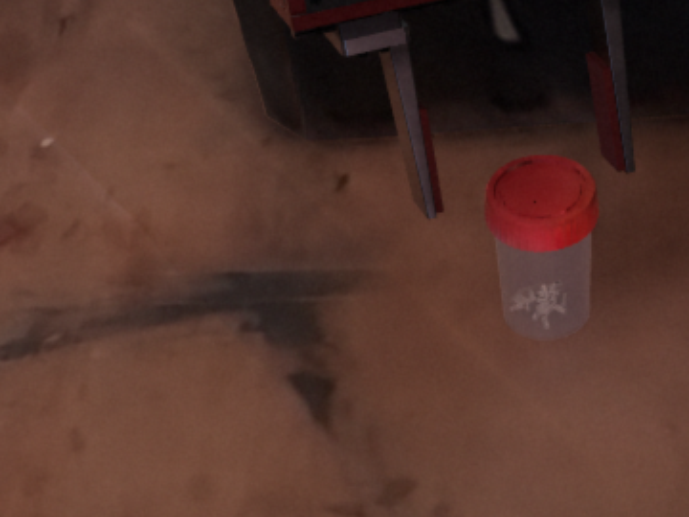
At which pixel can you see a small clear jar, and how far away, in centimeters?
(563, 280), 163.6 centimeters

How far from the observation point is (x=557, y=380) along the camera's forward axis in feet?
5.382

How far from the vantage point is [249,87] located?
5.874 ft

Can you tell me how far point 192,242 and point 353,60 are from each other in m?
0.098

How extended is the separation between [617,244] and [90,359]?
0.215 meters

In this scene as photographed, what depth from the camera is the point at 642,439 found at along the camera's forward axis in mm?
1612

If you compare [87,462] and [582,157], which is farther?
[582,157]

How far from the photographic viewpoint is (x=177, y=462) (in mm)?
1620

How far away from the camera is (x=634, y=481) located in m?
1.595

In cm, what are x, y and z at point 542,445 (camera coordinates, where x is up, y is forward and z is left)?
(-7.1, 161.4, -7.5)

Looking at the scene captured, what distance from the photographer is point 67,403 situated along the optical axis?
1.649m

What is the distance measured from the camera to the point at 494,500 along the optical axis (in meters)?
1.593

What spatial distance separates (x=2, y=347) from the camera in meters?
1.676

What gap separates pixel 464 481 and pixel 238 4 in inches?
9.41

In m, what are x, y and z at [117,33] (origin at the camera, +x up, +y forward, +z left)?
(0.096, 1.825, 0.097)

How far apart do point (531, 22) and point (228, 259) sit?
0.155 metres
